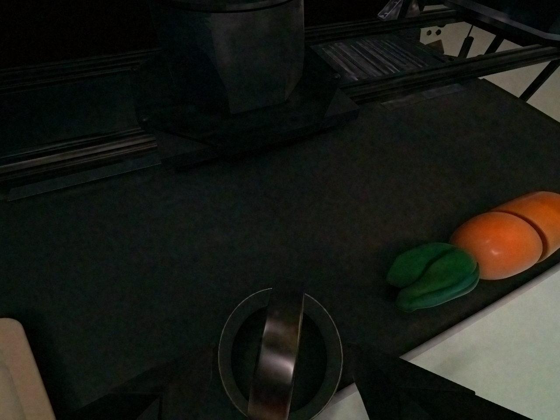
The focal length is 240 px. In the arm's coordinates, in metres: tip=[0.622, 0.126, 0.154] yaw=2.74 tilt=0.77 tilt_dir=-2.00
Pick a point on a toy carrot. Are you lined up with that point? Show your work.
Toy carrot: at (432, 273)
Where the gripper would land, going straight down: (278, 361)
Offset right in the image ≈ 0.087 m
Offset up in the image ≈ 0.041 m
Image right, in the arm's axes = (cos(yaw), sin(yaw)) = (cos(2.74), sin(2.74)) = (-0.920, 0.391)
Image up, in the arm's axes = (-sin(yaw), cos(yaw)) = (-0.391, -0.920)
Move = offset right * image right + offset up * image up = 0.087 * (-0.920, 0.391) + 0.041 * (-0.391, -0.920) = (-0.096, -0.004) m
Target = tip + move = (0.622, 0.126) + (-0.096, -0.004) = (0.526, 0.122) m
Distance to move = sqrt((-0.096)^2 + (-0.004)^2) = 0.096 m
Lined up (within 0.02 m)? 0.096 >= 0.02, so no
